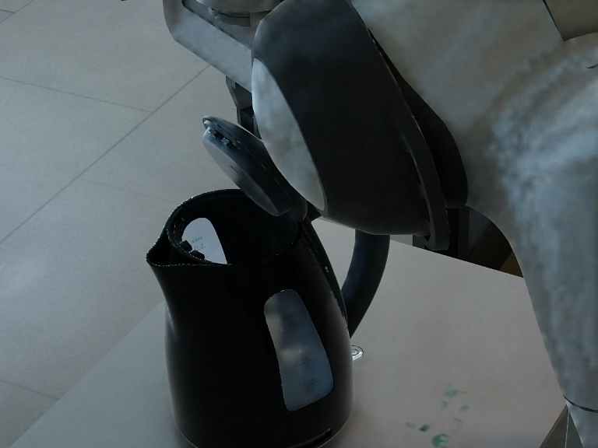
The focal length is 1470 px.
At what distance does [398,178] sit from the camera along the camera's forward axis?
1.798 feet

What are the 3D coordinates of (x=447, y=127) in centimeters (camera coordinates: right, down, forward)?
(5.4, -3.5, 54.0)

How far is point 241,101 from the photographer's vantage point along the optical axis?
3.757ft

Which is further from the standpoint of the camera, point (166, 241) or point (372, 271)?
point (372, 271)

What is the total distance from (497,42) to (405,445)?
2.488 ft

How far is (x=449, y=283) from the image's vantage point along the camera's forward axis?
4.755 ft

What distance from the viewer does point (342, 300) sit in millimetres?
1267

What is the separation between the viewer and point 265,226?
4.142ft

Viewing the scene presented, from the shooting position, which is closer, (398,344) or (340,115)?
(340,115)

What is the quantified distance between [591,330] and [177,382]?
753 mm

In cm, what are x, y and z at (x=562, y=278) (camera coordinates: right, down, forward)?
(9.2, 1.9, 51.2)

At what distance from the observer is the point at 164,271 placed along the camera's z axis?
1.14 meters

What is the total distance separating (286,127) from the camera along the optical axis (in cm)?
56.6

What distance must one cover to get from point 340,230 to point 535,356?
0.903 ft

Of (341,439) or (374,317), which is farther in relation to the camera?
(374,317)

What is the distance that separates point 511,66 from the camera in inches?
21.44

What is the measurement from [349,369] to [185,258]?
0.19 m
